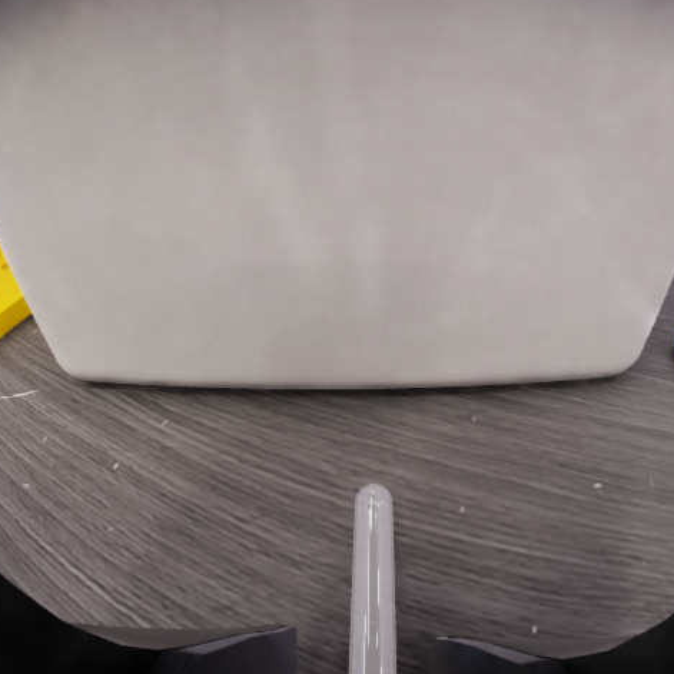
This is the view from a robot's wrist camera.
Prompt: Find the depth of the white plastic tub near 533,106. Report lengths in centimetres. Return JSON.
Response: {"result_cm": 9.8}

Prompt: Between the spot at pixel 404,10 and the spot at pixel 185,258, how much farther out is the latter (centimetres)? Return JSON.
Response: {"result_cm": 5.2}

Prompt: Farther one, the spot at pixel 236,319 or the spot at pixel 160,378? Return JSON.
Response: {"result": "spot at pixel 160,378"}

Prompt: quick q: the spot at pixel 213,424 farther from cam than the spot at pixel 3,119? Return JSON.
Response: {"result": true}

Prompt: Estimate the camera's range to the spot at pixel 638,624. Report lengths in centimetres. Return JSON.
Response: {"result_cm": 9.3}

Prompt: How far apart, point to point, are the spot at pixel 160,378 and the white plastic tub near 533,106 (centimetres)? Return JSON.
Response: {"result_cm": 16.4}

